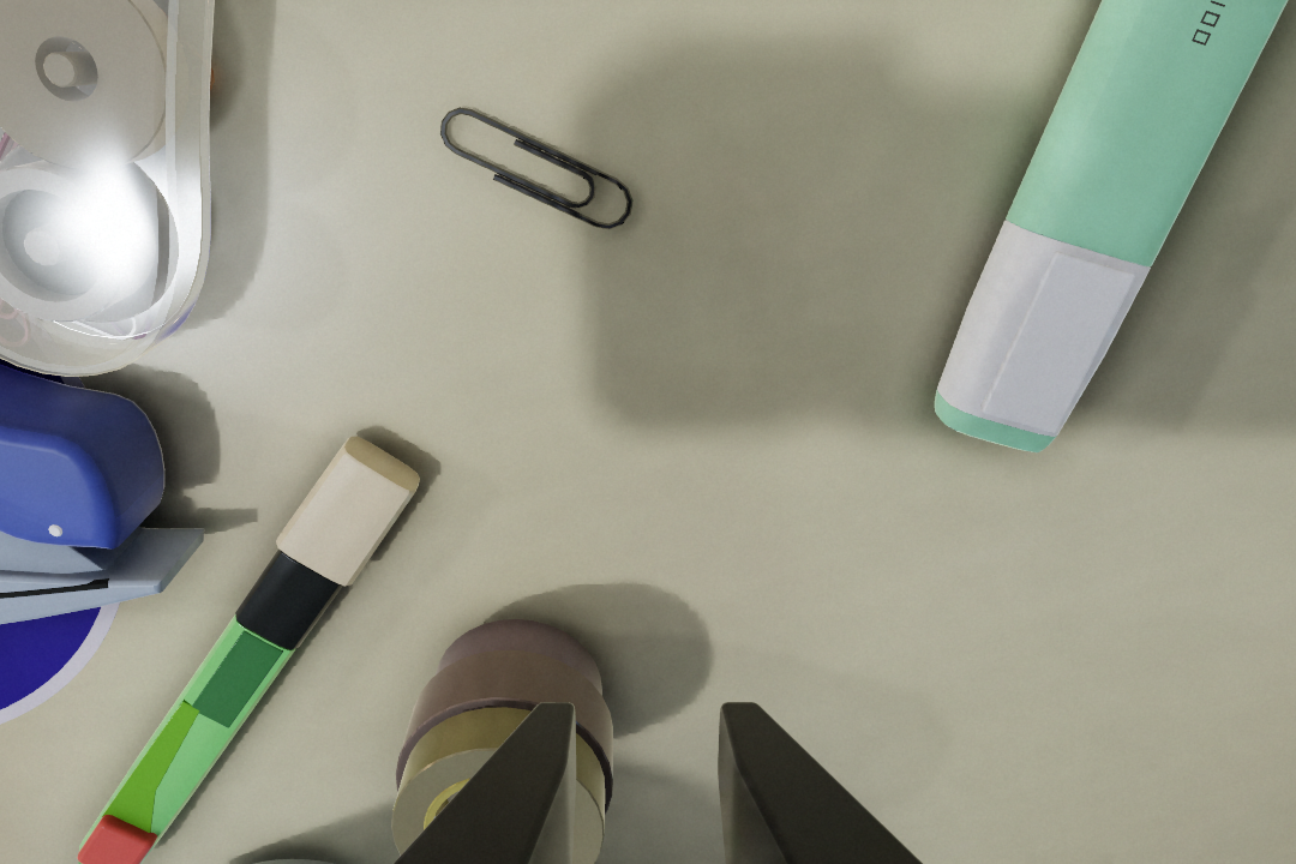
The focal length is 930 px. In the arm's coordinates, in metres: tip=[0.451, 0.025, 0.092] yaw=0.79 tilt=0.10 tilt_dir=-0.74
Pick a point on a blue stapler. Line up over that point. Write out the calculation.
Blue stapler: pixel (37, 550)
Where the gripper would land: (635, 454)
Error right in the picture ≈ -0.108 m
Error up in the picture ≈ -0.009 m
Picture right, in the arm's axes = (cos(yaw), sin(yaw)) = (cos(0.79), sin(0.79)) = (0.704, 0.710)
Picture up, in the arm's axes = (-sin(yaw), cos(yaw)) = (-0.710, 0.704)
Move = error right × picture right + error up × picture up = -0.108 × (0.704, 0.710) + (-0.009) × (-0.710, 0.704) = (-0.070, -0.083) m
Target = tip + move = (0.451, 0.025) + (-0.070, -0.083) = (0.381, -0.058) m
Distance to move = √((-0.070)² + (-0.083)²) = 0.109 m
Lined up to begin with (within 0.02 m)? 0.109 ≥ 0.02, so no
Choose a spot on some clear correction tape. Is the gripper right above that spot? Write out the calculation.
Clear correction tape: pixel (57, 141)
Where the gripper would land: (635, 454)
Error right in the picture ≈ -0.087 m
Error up in the picture ≈ 0.061 m
Picture right, in the arm's axes = (cos(yaw), sin(yaw)) = (cos(0.79), sin(0.79)) = (0.704, 0.710)
Picture up, in the arm's axes = (-sin(yaw), cos(yaw)) = (-0.710, 0.704)
Move = error right × picture right + error up × picture up = -0.087 × (0.704, 0.710) + 0.061 × (-0.710, 0.704) = (-0.105, -0.019) m
Target = tip + move = (0.451, 0.025) + (-0.105, -0.019) = (0.346, 0.006) m
Distance to move = √((-0.105)² + (-0.019)²) = 0.107 m
Lined up (within 0.02 m)? 0.107 ≥ 0.02, so no
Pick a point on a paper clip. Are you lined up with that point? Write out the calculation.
Paper clip: pixel (561, 154)
Where the gripper would land: (635, 454)
Error right in the picture ≈ -0.012 m
Error up in the picture ≈ 0.057 m
Picture right, in the arm's axes = (cos(yaw), sin(yaw)) = (cos(0.79), sin(0.79)) = (0.704, 0.710)
Picture up, in the arm's axes = (-sin(yaw), cos(yaw)) = (-0.710, 0.704)
Move = error right × picture right + error up × picture up = -0.012 × (0.704, 0.710) + 0.057 × (-0.710, 0.704) = (-0.049, 0.032) m
Target = tip + move = (0.451, 0.025) + (-0.049, 0.032) = (0.402, 0.057) m
Distance to move = √((-0.049)² + 0.032²) = 0.059 m
Lined up (within 0.02 m)? 0.059 ≥ 0.02, so no
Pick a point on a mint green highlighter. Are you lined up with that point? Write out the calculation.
Mint green highlighter: pixel (1109, 139)
Where the gripper would land: (635, 454)
Error right in the picture ≈ 0.073 m
Error up in the picture ≈ 0.061 m
Picture right, in the arm's axes = (cos(yaw), sin(yaw)) = (cos(0.79), sin(0.79)) = (0.704, 0.710)
Picture up, in the arm's axes = (-sin(yaw), cos(yaw)) = (-0.710, 0.704)
Move = error right × picture right + error up × picture up = 0.073 × (0.704, 0.710) + 0.061 × (-0.710, 0.704) = (0.008, 0.095) m
Target = tip + move = (0.451, 0.025) + (0.008, 0.095) = (0.459, 0.120) m
Distance to move = √(0.008² + 0.095²) = 0.095 m
Lined up (within 0.02 m)? 0.095 ≥ 0.02, so no
